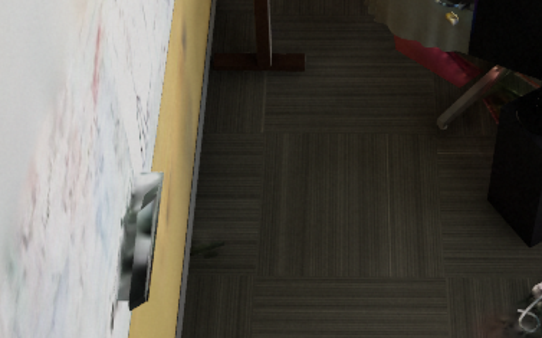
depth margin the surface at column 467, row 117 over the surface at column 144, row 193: 150 centimetres.
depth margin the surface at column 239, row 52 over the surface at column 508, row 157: 76 centimetres.
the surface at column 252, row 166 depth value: 405 centimetres.
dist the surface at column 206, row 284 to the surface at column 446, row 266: 77 centimetres.
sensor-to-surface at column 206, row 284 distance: 375 centimetres.
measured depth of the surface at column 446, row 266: 376 centimetres.
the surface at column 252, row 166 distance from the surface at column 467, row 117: 80 centimetres.
